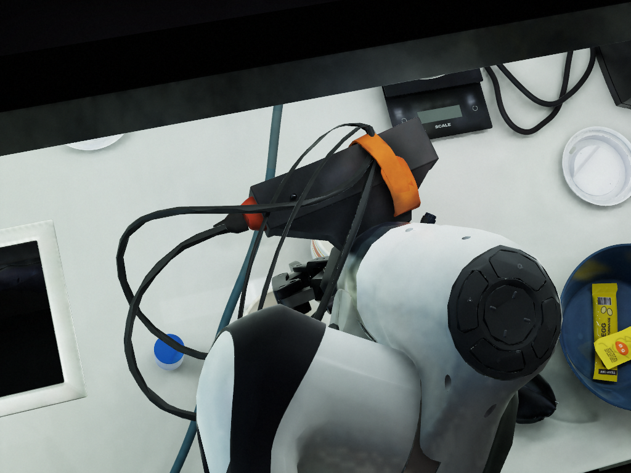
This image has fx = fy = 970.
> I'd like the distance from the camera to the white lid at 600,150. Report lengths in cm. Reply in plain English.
Somewhere near 112.2 centimetres.
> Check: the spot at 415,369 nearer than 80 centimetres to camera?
Yes.
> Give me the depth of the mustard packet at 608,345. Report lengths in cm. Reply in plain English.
105.0 centimetres or so.
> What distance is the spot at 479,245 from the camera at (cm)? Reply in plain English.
Estimated at 52.6 centimetres.
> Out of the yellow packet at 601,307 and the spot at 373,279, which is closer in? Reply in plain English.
The spot at 373,279, I think.
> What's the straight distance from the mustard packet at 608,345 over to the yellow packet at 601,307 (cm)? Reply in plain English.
approx 4.3 centimetres
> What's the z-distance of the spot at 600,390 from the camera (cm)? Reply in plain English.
About 102.2 centimetres.
